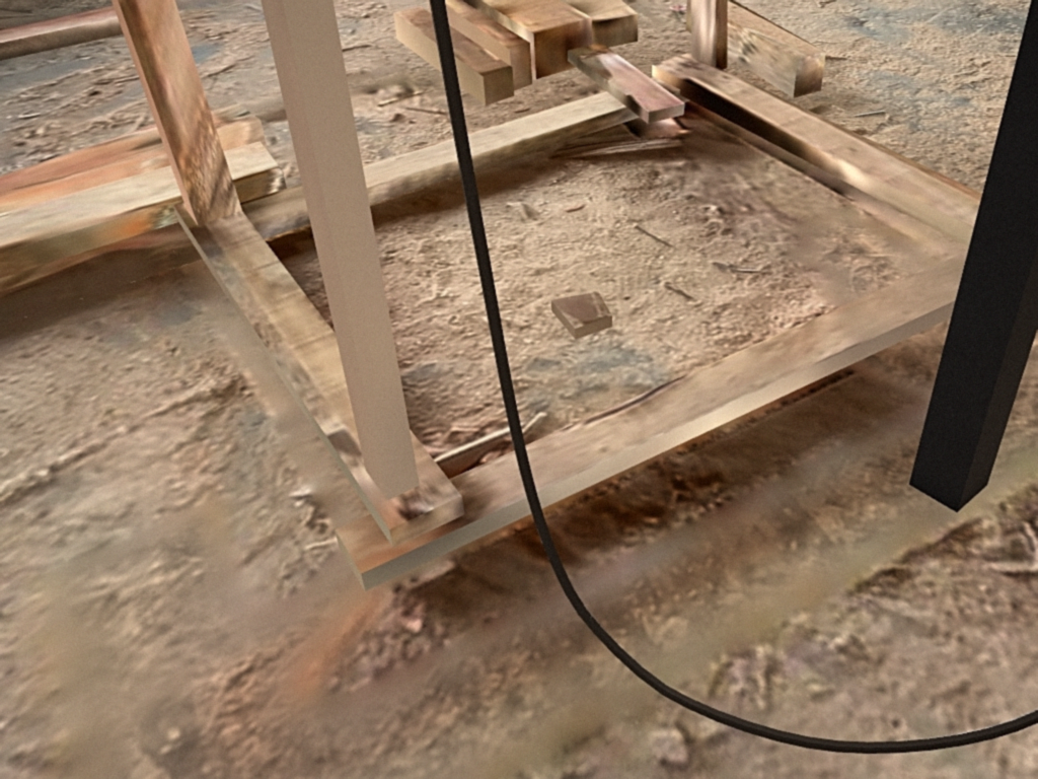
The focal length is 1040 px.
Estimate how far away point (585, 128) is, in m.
1.31
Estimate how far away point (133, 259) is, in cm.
111.6
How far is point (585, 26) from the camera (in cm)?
144.3
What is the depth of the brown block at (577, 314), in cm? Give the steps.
Physical span ≈ 4.7 cm
Edges: (559, 321), (606, 305)
Span in the image = sqrt((606 - 559)^2 + (321 - 305)^2) = 50 px
Distance = focal length * physical span / span in the image = 1040 * 4.7 / 50 = 97.8 cm
